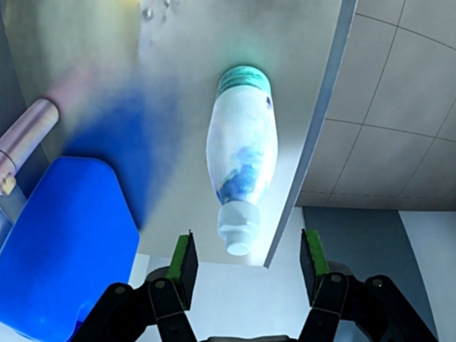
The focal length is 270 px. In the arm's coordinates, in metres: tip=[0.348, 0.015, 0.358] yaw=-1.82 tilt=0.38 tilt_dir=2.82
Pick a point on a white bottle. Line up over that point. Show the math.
White bottle: pixel (252, 121)
Where the gripper would land: (249, 63)
Gap right in the picture ~ 0.003 m
Gap up in the picture ~ -0.003 m
Picture right, in the arm's axes = (cos(yaw), sin(yaw)) = (cos(-1.82), sin(-1.82)) = (-0.247, -0.969)
Picture up, in the arm's axes = (-sin(yaw), cos(yaw)) = (0.969, -0.247)
Move = gap right * picture right + gap up * picture up = 0.003 * (-0.247, -0.969) + (-0.003) * (0.969, -0.247) = (-0.004, -0.002) m
New position = tip + move = (0.348, 0.015) + (-0.004, -0.002) = (0.344, 0.013) m
Distance to move = sqrt((-0.004)**2 + (-0.002)**2) = 0.004 m
Already lined up (within 0.02 m)? 0.004 < 0.02, so yes
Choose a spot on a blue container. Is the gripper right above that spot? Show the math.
Blue container: pixel (32, 296)
Where the gripper would land: (249, 63)
Gap right in the picture ~ -0.308 m
Gap up in the picture ~ -0.162 m
Picture right, in the arm's axes = (cos(yaw), sin(yaw)) = (cos(-1.82), sin(-1.82)) = (-0.247, -0.969)
Picture up, in the arm's axes = (-sin(yaw), cos(yaw)) = (0.969, -0.247)
Move = gap right * picture right + gap up * picture up = -0.308 * (-0.247, -0.969) + (-0.162) * (0.969, -0.247) = (-0.081, 0.338) m
New position = tip + move = (0.348, 0.015) + (-0.081, 0.338) = (0.267, 0.353) m
Distance to move = sqrt((-0.081)**2 + 0.338**2) = 0.348 m
Lined up (within 0.02 m)? 0.348 >= 0.02, so no
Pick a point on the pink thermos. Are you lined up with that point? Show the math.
Pink thermos: pixel (30, 132)
Where the gripper would land: (249, 63)
Gap right in the picture ~ -0.363 m
Gap up in the picture ~ -0.038 m
Picture right, in the arm's axes = (cos(yaw), sin(yaw)) = (cos(-1.82), sin(-1.82)) = (-0.247, -0.969)
Picture up, in the arm's axes = (-sin(yaw), cos(yaw)) = (0.969, -0.247)
Move = gap right * picture right + gap up * picture up = -0.363 * (-0.247, -0.969) + (-0.038) * (0.969, -0.247) = (0.053, 0.361) m
New position = tip + move = (0.348, 0.015) + (0.053, 0.361) = (0.401, 0.376) m
Distance to move = sqrt(0.053**2 + 0.361**2) = 0.365 m
Lined up (within 0.02 m)? 0.365 >= 0.02, so no
